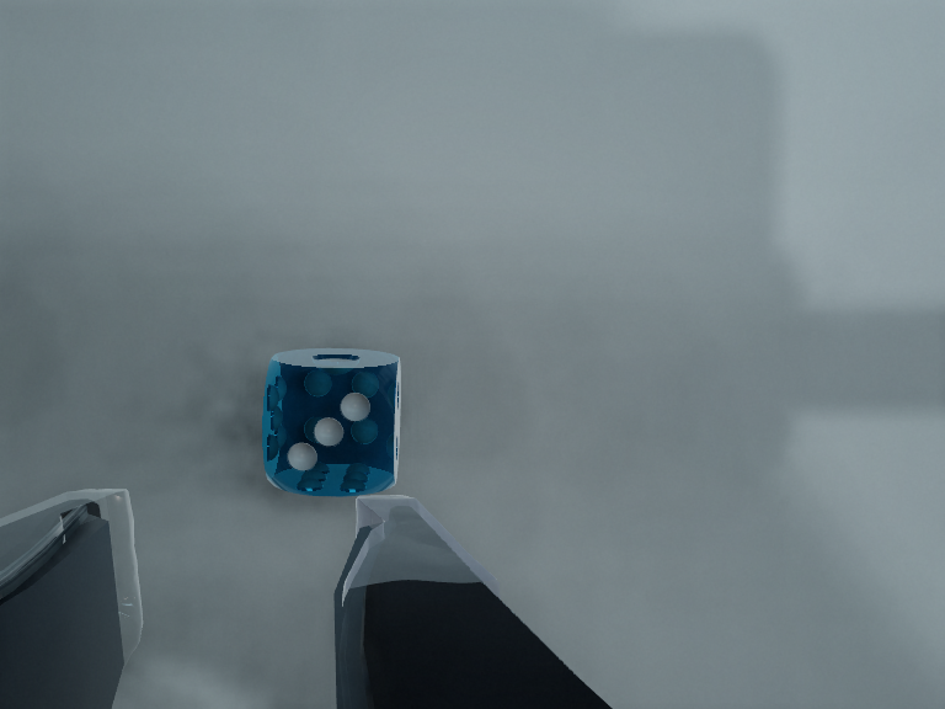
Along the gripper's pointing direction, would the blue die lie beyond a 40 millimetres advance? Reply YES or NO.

NO.

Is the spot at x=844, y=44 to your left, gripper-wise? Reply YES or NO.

NO.

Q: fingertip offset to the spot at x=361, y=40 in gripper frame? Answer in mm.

right 5; up 35; forward 42

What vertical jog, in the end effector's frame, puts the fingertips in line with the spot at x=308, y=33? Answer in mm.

up 35

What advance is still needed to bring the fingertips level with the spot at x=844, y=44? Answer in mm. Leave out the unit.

43

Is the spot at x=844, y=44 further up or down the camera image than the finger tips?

Up.

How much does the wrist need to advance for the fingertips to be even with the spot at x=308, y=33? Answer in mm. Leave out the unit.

42

